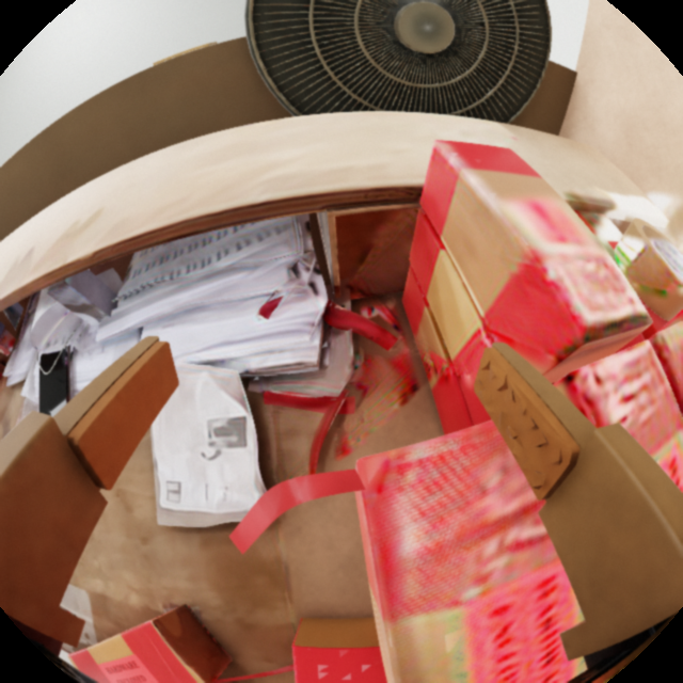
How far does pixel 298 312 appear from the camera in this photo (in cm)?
30.9

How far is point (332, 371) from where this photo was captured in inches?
12.00

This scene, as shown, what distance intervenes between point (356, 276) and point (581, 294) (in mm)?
283

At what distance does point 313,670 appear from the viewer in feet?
0.400

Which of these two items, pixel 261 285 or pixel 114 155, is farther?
pixel 114 155

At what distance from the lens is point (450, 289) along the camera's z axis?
220 mm

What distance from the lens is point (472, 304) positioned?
0.630 ft

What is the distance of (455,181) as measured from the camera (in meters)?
0.178

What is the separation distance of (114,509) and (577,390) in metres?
0.430

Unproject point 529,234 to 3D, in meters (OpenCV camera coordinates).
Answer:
(0.101, -0.058, 0.131)

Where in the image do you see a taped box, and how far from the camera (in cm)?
[550,304], 11.6 cm

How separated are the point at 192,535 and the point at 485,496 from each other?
0.292m

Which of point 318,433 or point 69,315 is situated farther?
point 69,315

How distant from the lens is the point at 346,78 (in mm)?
338

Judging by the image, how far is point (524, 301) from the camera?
13.5 cm

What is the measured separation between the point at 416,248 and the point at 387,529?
0.833 feet

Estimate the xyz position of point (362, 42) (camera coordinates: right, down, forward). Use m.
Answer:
(0.031, -0.444, 0.282)

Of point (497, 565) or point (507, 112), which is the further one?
point (507, 112)
